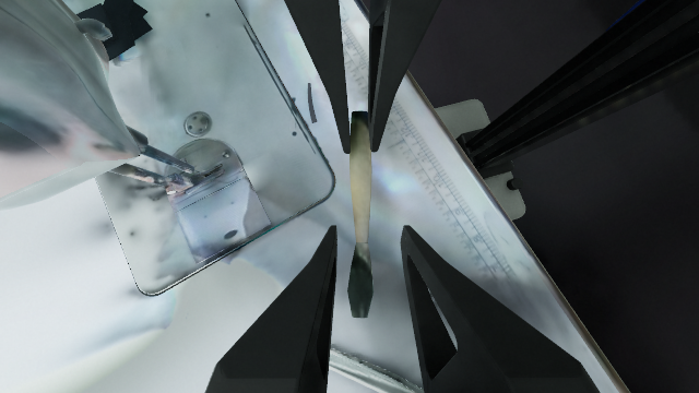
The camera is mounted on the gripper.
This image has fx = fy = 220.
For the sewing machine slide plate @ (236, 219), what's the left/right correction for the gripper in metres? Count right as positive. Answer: -0.101
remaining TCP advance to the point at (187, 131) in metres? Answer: 0.102
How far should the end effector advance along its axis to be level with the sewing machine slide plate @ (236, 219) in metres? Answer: 0.045
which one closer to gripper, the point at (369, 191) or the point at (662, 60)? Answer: point at (369, 191)
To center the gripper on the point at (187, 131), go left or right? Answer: left
